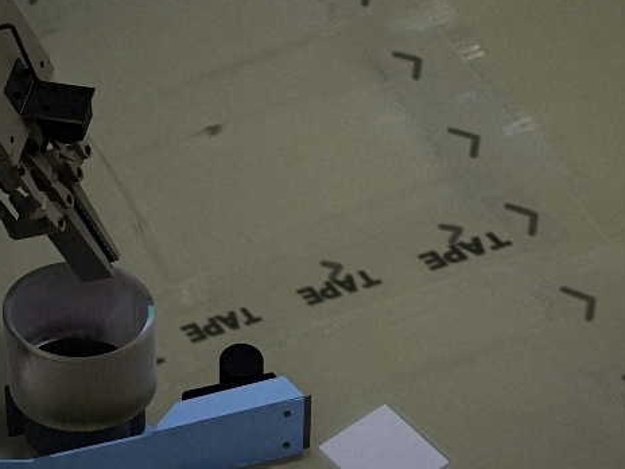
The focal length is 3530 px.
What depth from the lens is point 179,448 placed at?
2.05m

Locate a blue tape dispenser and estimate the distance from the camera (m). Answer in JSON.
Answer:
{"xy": [244, 410], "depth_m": 2.034}

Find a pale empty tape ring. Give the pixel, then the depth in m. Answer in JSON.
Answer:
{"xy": [27, 316], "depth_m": 2.009}

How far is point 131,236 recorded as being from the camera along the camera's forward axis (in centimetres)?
218.8

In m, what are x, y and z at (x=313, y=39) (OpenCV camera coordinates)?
(0.000, -0.127, 2.299)

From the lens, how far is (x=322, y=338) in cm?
213.9

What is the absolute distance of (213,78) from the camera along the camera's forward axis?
7.463 ft

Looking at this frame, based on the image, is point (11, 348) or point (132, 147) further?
point (132, 147)

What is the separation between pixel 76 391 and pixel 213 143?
0.33 metres

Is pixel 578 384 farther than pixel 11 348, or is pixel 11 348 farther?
pixel 578 384

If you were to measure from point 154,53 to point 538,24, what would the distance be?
252 millimetres

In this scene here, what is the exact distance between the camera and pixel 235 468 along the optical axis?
207.4cm

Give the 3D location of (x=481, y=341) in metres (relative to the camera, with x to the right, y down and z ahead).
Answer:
(0.102, 0.065, 2.140)

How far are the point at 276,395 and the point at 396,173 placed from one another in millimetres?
239

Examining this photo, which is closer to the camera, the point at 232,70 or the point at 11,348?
the point at 11,348

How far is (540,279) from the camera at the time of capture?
2.17 meters

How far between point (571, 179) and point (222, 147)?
221mm

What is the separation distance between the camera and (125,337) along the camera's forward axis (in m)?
2.03

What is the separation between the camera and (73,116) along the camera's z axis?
190.8 centimetres
